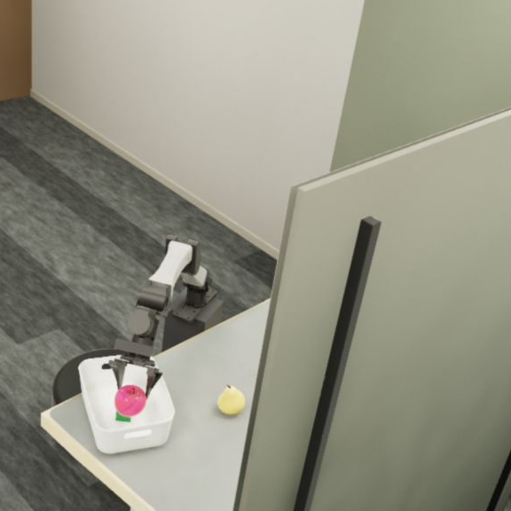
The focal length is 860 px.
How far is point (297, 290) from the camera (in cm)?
134.1
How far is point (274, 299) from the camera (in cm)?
133.3
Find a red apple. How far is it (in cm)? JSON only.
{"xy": [125, 402], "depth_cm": 215.8}
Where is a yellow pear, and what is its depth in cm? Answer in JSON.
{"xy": [231, 402], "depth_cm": 230.9}
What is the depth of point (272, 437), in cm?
151.8
